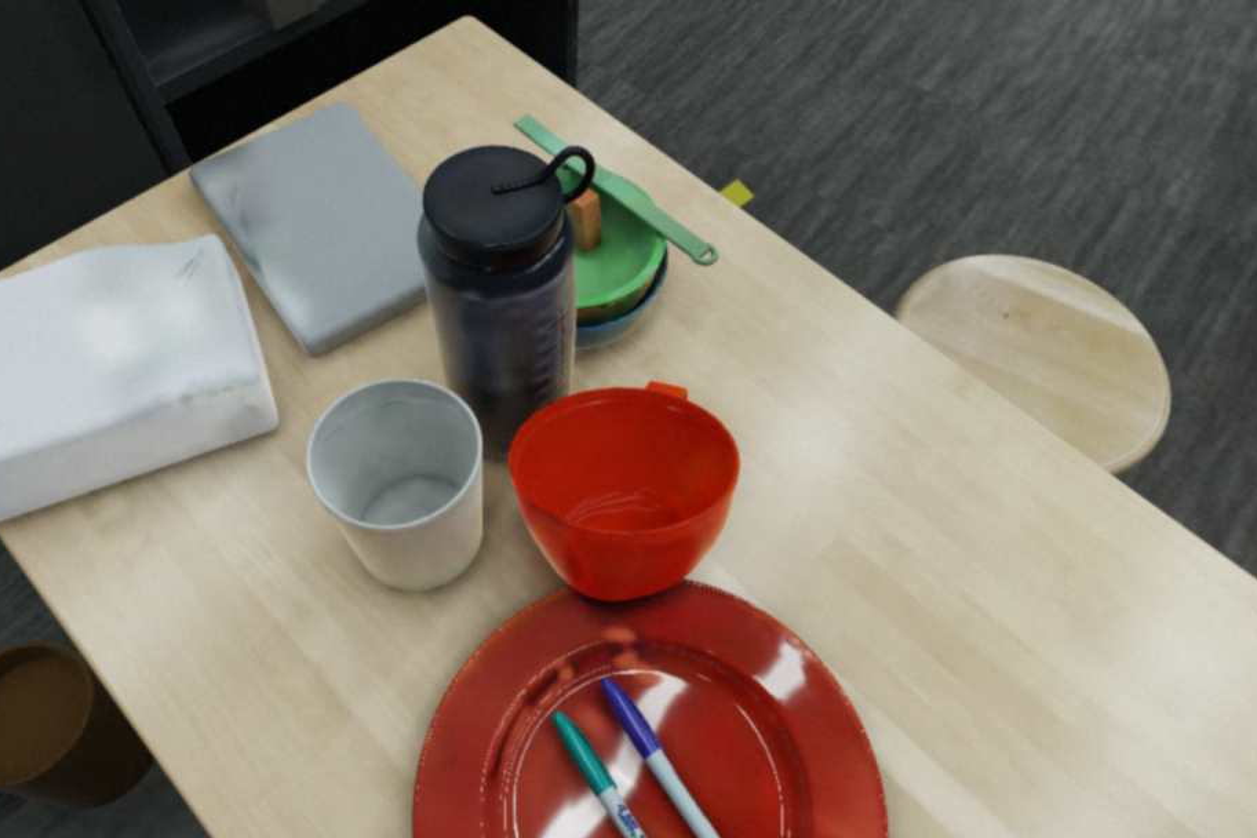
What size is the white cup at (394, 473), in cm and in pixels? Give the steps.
Physical size ~ 13.6 cm
Opposite edges: (394, 377), (394, 586)
Size in the image = 586 - 377 = 209 px
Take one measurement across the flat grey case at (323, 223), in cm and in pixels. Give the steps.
Physical size ~ 15.1 cm
Opposite edges: (251, 272), (403, 171)
Size in the image = sqrt((403 - 251)**2 + (272 - 171)**2) = 182 px
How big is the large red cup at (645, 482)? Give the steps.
Physical size ~ 13.6 cm
Opposite edges: (525, 523), (738, 452)
Size in the image = sqrt((738 - 525)**2 + (523 - 452)**2) = 225 px
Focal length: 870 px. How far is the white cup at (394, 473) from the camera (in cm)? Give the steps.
Depth = focal length * physical size / size in the image = 870 * 13.6 / 209 = 56.6 cm
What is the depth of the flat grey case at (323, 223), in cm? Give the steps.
Depth = focal length * physical size / size in the image = 870 * 15.1 / 182 = 72.2 cm
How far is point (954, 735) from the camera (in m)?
0.534
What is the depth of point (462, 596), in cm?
56.9
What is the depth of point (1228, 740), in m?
0.537
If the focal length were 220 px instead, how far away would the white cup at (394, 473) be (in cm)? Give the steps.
Depth = focal length * physical size / size in the image = 220 * 13.6 / 209 = 14.3 cm
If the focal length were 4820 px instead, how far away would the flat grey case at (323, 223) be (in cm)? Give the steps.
Depth = focal length * physical size / size in the image = 4820 * 15.1 / 182 = 399.9 cm
